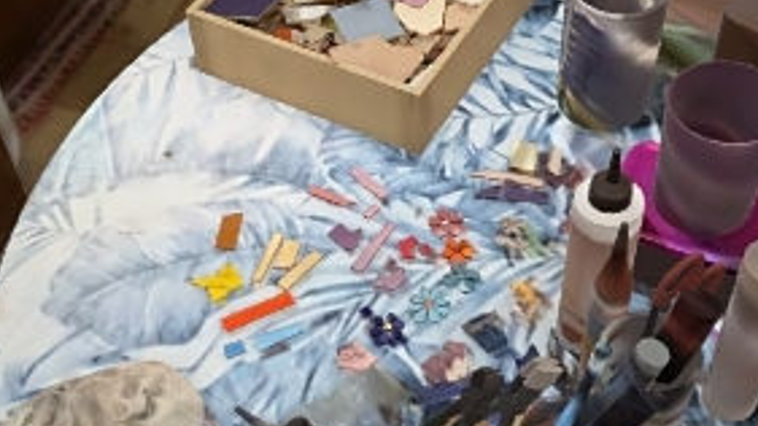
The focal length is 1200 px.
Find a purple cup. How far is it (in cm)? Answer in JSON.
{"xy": [716, 155], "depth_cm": 97.6}
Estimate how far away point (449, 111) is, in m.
1.277
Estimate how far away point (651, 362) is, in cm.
88.6
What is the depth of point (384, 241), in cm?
118.5
